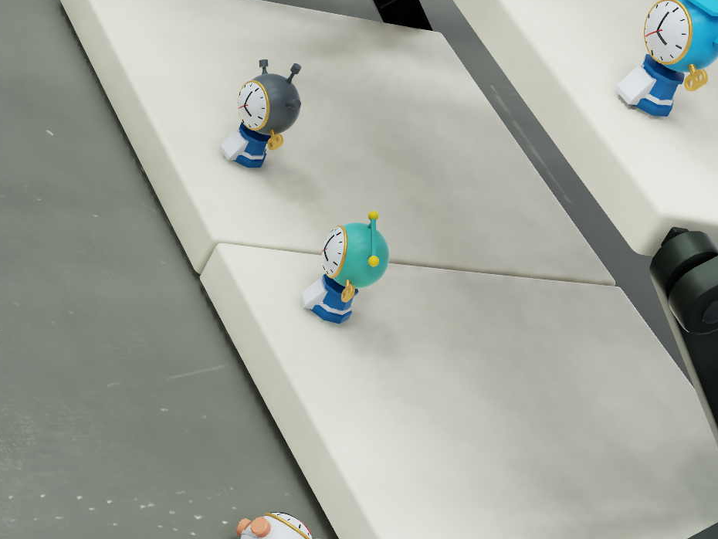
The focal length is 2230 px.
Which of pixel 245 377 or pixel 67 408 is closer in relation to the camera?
pixel 67 408

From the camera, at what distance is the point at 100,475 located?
2.939ft

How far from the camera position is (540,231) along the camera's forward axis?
1168 mm

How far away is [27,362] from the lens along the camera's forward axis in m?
0.933

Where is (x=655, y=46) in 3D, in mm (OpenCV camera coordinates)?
(108, -81, 814)

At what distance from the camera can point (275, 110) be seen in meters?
1.066

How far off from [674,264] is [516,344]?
1.001 feet

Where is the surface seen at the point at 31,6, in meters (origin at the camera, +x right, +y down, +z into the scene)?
(-0.172, -0.138, 1.174)

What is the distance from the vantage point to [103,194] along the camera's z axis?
1.060 meters

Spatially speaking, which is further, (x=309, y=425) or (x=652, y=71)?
(x=309, y=425)

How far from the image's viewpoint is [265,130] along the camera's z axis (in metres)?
1.072

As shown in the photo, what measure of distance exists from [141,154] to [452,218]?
164mm

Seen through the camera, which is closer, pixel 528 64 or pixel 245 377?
pixel 528 64

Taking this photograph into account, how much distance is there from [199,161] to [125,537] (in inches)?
10.08

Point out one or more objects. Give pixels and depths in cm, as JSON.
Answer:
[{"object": "teal toy", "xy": [358, 257], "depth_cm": 98.6}, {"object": "blue toy", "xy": [692, 26], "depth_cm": 80.5}, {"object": "dark grey toy", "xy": [263, 116], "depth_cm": 106.6}]

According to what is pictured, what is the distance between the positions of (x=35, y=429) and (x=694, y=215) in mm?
289

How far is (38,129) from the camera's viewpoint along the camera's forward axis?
3.549ft

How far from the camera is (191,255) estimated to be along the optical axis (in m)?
1.040
